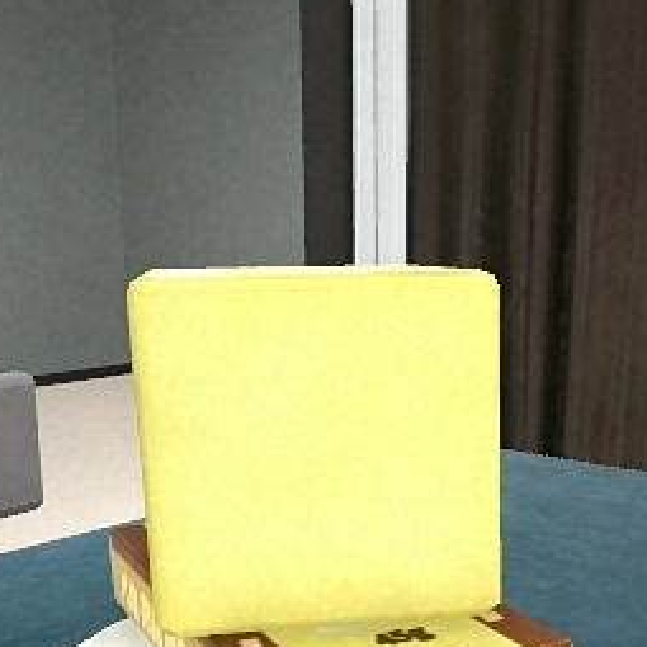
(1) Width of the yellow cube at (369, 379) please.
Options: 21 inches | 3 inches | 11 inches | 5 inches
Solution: 3 inches
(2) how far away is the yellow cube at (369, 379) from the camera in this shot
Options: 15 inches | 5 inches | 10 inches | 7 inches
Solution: 7 inches
